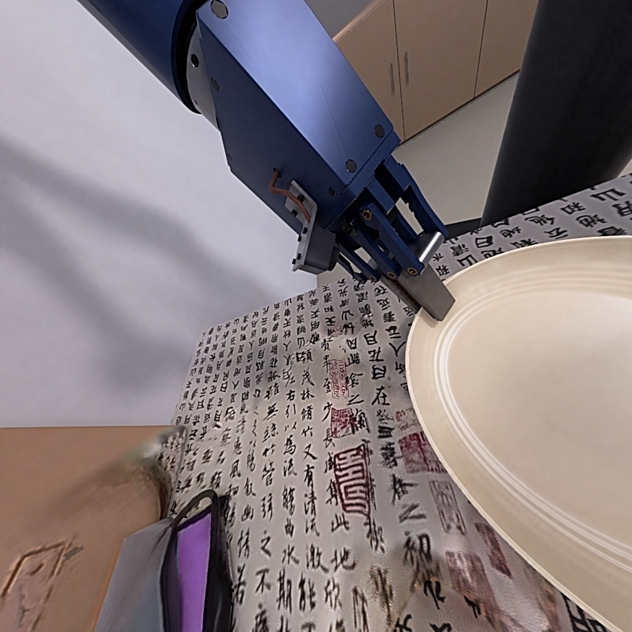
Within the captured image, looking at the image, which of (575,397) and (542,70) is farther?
(542,70)

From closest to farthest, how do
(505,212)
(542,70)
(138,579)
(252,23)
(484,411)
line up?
(252,23) → (484,411) → (138,579) → (542,70) → (505,212)

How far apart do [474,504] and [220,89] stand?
0.228 metres

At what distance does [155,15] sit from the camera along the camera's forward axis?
7.7 centimetres

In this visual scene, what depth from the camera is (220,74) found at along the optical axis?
3.00 inches

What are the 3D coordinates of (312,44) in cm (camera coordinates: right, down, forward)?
(-0.1, -10.9, 7.5)

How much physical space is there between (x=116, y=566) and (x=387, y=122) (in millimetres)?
489

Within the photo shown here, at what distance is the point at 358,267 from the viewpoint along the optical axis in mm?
150

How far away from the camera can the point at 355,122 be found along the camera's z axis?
0.082 meters

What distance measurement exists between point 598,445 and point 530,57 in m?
0.434

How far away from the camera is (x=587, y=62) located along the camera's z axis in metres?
0.201

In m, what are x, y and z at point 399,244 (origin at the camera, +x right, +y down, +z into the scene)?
(0.046, -0.039, 0.101)

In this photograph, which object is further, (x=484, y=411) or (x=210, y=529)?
(x=210, y=529)

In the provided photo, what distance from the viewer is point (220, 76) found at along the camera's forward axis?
77 mm

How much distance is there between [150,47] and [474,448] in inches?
10.65

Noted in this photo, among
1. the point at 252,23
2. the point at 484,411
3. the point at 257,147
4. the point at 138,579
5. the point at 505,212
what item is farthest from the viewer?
the point at 505,212

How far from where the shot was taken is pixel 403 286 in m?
0.142

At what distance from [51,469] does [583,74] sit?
769 mm

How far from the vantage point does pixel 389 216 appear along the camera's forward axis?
0.366 feet

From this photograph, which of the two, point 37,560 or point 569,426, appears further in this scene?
point 37,560

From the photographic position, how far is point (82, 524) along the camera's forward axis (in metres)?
0.228

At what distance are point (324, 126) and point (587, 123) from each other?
40.2cm

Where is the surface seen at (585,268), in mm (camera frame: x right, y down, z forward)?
(191, -34, 132)
